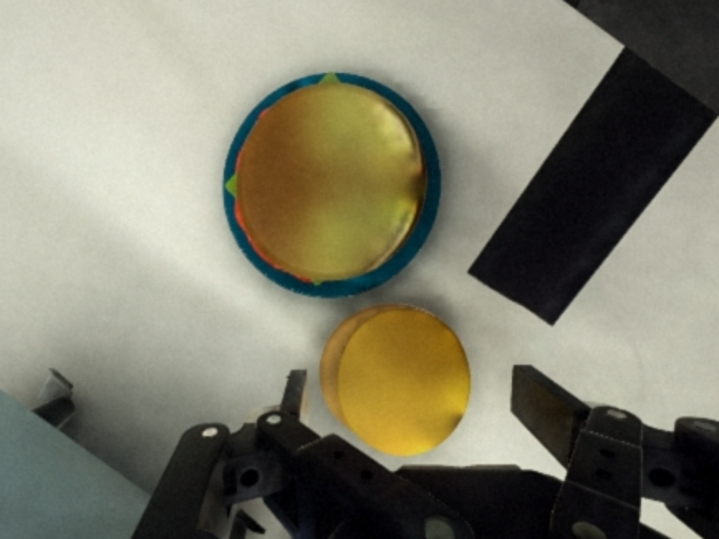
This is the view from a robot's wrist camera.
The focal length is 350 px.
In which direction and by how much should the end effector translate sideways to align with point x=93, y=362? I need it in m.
The side offset from the fingertips to point x=93, y=362 works out to 0.165 m to the left.
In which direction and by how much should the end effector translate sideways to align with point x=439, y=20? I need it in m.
The side offset from the fingertips to point x=439, y=20 works out to 0.013 m to the right.
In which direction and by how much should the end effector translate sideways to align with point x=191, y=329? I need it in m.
The side offset from the fingertips to point x=191, y=329 works out to 0.107 m to the left.
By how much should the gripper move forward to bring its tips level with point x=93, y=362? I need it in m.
Measured along the approach axis, the fingertips are short of point x=93, y=362 by 0.024 m.
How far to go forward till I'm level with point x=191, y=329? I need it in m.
Depth-wise, along the approach, point x=191, y=329 lies in front of the fingers by 0.022 m.
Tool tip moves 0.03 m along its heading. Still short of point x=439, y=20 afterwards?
No
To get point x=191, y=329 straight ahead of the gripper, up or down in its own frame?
In the gripper's frame, pointing straight at point x=191, y=329 requires the gripper to move up.
